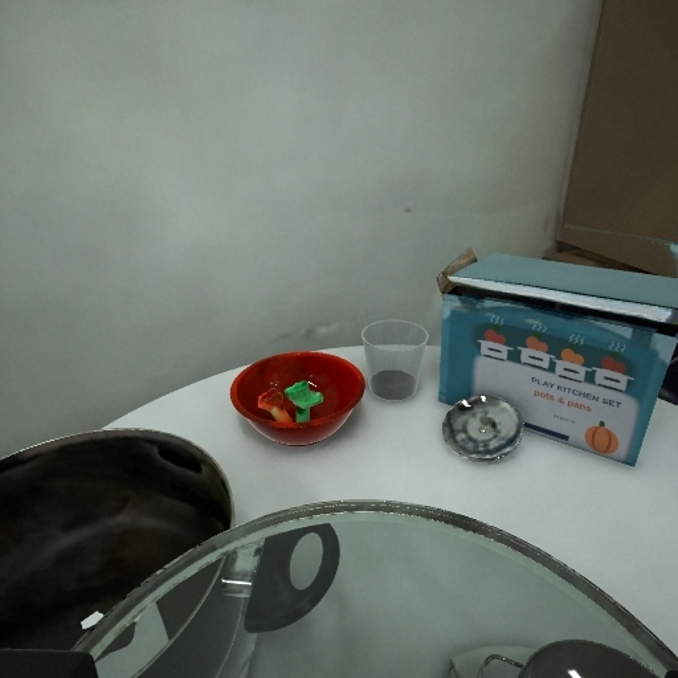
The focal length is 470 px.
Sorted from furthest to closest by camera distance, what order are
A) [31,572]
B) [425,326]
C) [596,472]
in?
1. [425,326]
2. [596,472]
3. [31,572]

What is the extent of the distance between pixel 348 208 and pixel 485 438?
0.529 m

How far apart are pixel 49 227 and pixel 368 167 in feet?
1.782

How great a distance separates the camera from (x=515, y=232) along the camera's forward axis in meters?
1.095

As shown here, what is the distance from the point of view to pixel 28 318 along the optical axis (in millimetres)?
754

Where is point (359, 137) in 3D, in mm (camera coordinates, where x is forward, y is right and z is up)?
(849, 37, 364)

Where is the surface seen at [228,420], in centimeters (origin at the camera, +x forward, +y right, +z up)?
(61.1, -14.4, -10.6)

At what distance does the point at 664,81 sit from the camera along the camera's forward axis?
84.1 centimetres

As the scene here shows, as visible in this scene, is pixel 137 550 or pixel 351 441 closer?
pixel 137 550

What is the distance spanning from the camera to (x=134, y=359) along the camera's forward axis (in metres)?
0.853

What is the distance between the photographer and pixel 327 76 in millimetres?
783

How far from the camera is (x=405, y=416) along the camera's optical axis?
0.610 meters

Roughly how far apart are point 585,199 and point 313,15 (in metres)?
0.687

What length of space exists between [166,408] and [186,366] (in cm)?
27.2

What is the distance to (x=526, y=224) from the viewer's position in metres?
1.098

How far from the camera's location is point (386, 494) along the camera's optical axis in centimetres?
49.3

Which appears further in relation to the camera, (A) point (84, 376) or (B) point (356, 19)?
(A) point (84, 376)
